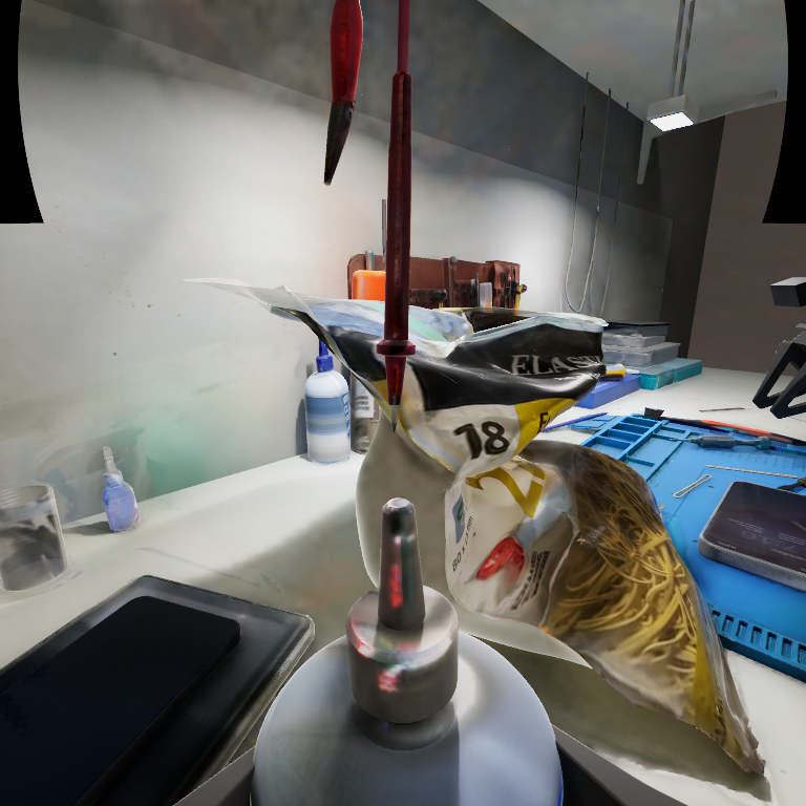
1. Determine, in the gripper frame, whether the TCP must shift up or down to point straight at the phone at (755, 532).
Down
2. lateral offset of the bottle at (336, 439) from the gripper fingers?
Left 7.4 cm
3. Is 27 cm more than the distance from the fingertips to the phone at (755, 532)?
No
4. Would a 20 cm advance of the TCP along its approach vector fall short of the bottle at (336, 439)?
Yes
